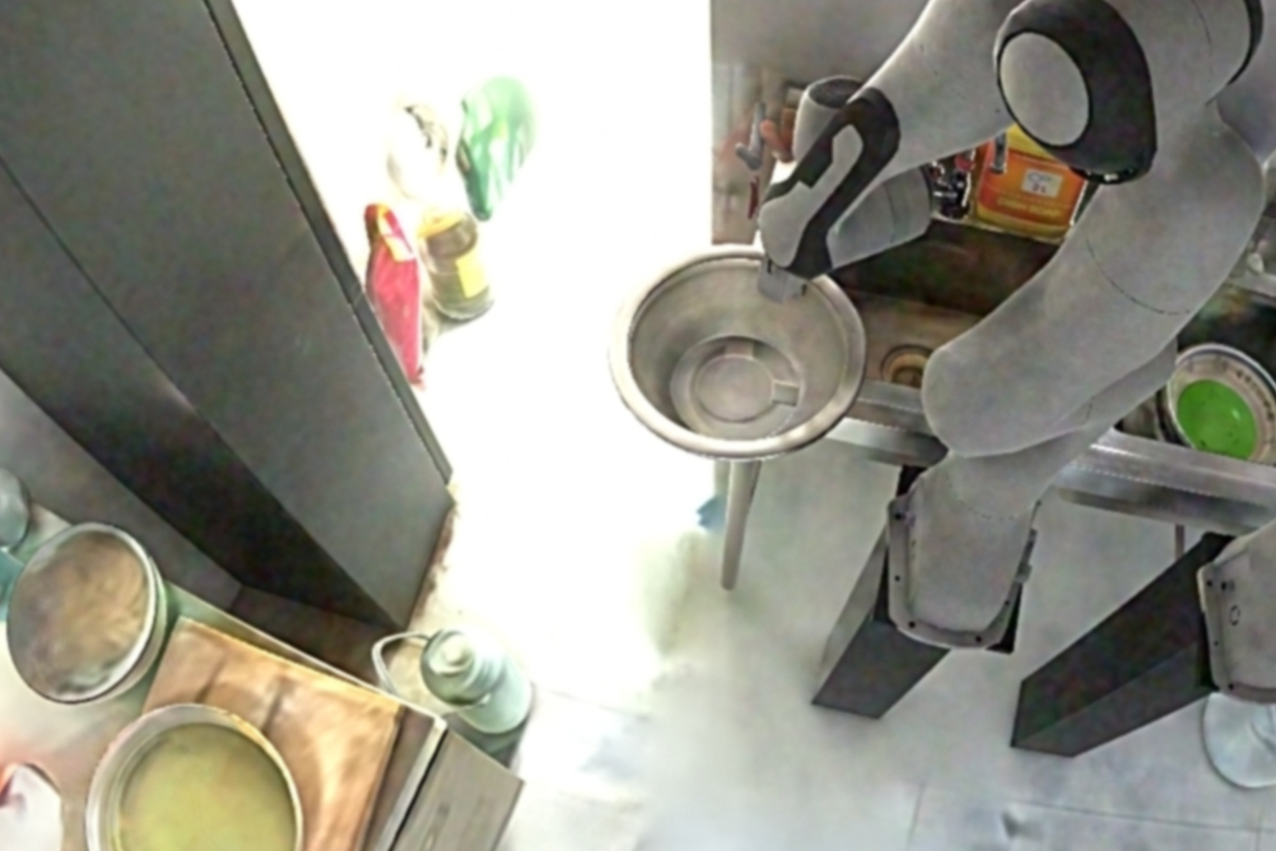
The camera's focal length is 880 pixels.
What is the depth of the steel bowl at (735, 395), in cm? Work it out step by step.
Real size: about 30.3 cm
Edge pixels: (619, 304), (852, 406)
Apparent size = sqrt((852 - 619)^2 + (406 - 304)^2) = 254 px
Distance from the camera = focal length * real size / apparent size = 880 * 30.3 / 254 = 105.0 cm
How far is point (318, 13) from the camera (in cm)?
189.0
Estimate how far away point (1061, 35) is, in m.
0.40
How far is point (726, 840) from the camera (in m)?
1.45
